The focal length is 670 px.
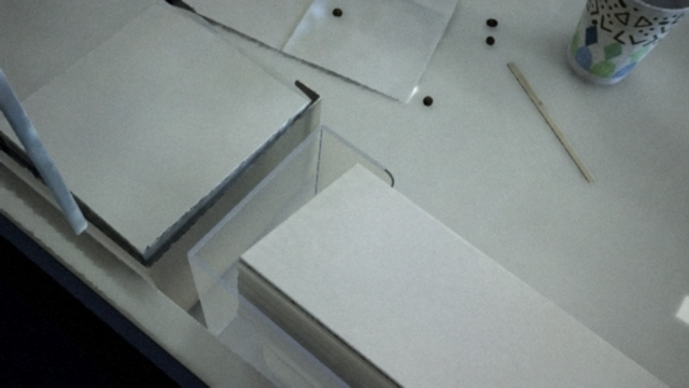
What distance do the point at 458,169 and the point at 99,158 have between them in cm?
29.1

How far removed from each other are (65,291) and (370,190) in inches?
12.84

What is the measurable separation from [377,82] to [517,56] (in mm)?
140

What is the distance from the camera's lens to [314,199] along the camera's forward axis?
0.33 meters

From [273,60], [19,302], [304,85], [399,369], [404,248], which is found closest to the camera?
[399,369]

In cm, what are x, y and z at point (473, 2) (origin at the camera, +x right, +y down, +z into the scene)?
(12.6, -18.6, 65.3)

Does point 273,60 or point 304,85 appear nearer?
point 304,85

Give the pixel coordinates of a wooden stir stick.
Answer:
[543,109]

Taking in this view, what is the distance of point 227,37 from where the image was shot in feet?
1.98

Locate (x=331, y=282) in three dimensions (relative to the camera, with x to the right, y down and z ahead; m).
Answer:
(-0.006, 0.041, 0.307)

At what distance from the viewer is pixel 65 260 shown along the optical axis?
38.6 cm

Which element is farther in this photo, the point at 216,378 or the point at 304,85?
the point at 304,85

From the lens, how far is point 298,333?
0.33m

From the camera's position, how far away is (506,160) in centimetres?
57.0

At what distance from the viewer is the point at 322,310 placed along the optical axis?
299 millimetres

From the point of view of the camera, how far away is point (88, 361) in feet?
4.25

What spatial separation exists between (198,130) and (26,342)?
1082 mm

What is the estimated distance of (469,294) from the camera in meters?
0.31
